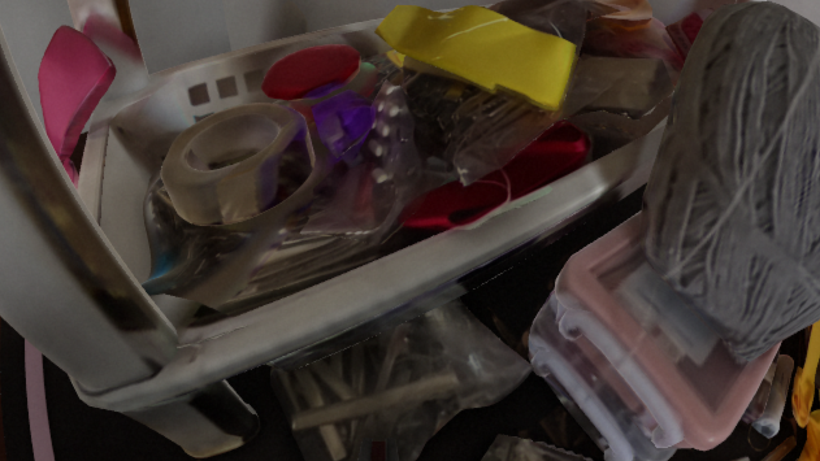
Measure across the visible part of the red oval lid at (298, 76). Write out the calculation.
Actual size ≈ 5.4 cm
Edges: (262, 89), (359, 57)
Size in the image = sqrt((359 - 262)^2 + (89 - 57)^2) = 102 px
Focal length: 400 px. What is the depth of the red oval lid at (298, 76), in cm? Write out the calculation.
Depth = focal length * actual size / size in the image = 400 * 5.4 / 102 = 21.2 cm
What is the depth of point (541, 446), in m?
0.129
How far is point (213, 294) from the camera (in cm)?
12.4
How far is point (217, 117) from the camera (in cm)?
17.2
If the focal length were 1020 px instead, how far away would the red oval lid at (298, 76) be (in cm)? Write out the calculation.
Depth = focal length * actual size / size in the image = 1020 * 5.4 / 102 = 54.0 cm
